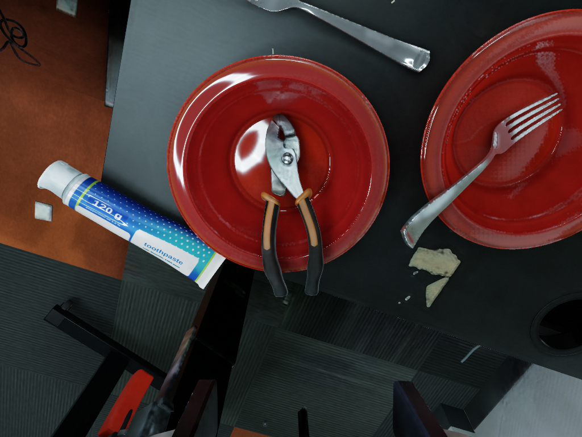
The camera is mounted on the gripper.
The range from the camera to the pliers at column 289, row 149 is 289mm.
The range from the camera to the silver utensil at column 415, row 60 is 275mm.
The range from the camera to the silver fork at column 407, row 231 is 252mm.
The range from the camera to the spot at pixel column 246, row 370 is 1414mm.
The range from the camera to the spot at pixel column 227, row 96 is 252mm.
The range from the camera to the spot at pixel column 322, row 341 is 1341mm.
